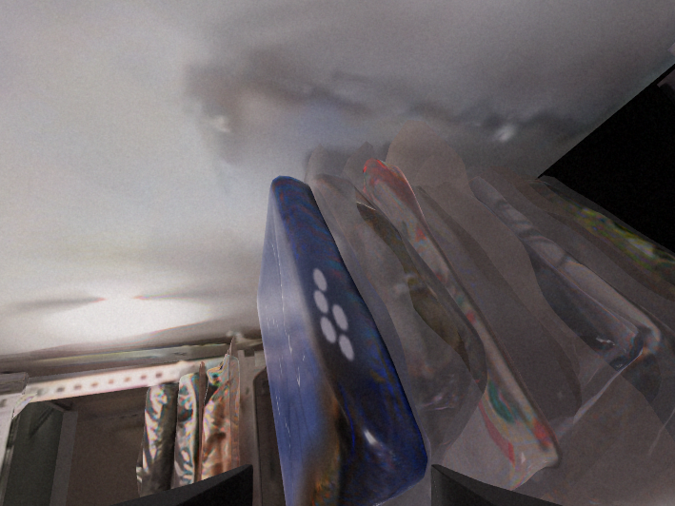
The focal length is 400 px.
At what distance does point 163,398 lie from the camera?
29.13 inches

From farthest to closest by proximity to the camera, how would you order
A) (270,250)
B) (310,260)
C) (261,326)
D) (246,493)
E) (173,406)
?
(173,406) → (261,326) → (270,250) → (310,260) → (246,493)

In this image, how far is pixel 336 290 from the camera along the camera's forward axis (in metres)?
0.210

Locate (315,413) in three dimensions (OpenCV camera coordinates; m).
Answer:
(-0.011, 0.081, 0.211)

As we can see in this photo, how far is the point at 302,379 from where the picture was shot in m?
0.235

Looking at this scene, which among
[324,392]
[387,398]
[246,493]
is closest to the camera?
[246,493]

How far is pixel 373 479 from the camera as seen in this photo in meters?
0.173

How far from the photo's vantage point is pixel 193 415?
2.330 feet

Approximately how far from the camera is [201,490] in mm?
97

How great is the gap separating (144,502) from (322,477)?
12.7 cm

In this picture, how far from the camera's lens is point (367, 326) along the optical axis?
195mm

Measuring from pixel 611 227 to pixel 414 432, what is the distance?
26.2cm

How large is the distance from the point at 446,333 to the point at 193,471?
0.633 m

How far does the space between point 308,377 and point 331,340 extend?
0.048 m

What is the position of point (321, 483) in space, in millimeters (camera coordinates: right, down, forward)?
(-7, 108, 197)

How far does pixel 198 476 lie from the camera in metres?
0.678

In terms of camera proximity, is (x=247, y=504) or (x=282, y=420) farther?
(x=282, y=420)

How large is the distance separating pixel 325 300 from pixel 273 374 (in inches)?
5.10

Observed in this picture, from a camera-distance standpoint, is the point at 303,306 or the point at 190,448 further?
the point at 190,448

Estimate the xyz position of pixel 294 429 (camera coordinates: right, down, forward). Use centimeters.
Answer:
(-2.5, 10.5, 24.9)

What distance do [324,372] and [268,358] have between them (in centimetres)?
15.4

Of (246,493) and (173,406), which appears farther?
(173,406)

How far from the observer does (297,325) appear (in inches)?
9.31
